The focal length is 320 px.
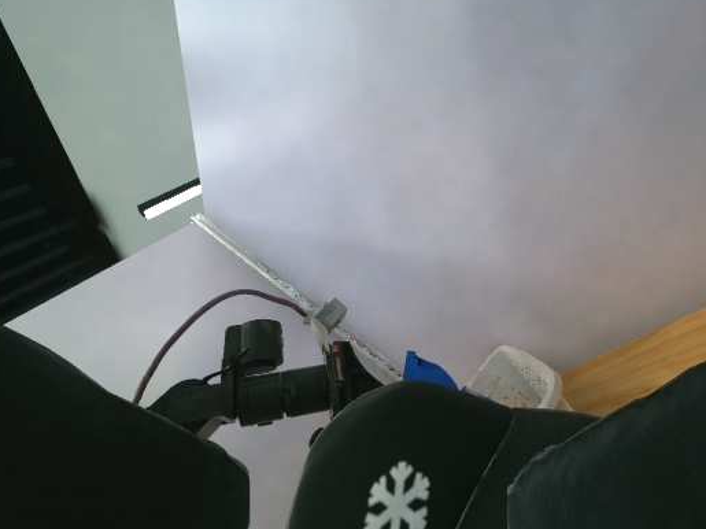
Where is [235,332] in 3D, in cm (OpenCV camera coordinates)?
(-14.7, 8.8, 42.8)

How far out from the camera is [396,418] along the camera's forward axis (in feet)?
0.583

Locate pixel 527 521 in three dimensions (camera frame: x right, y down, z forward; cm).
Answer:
(2.9, 4.2, 5.0)

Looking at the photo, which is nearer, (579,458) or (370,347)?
(579,458)

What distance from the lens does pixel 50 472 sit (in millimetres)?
29

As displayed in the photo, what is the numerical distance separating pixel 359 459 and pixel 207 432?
0.294 meters

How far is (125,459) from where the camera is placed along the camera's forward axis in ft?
0.121

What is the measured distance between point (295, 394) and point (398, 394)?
0.223m

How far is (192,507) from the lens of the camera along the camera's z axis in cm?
4.8

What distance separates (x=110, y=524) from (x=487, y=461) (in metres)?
0.166

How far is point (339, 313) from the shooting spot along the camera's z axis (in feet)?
1.422

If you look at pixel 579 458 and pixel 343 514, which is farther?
pixel 343 514

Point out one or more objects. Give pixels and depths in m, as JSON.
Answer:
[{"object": "white plastic basket", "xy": [517, 373], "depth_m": 0.546}]

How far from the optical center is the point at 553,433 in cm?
14.5

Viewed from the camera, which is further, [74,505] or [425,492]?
[425,492]

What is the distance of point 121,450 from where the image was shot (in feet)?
0.119

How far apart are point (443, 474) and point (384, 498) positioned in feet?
0.097

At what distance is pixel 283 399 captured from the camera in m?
0.393
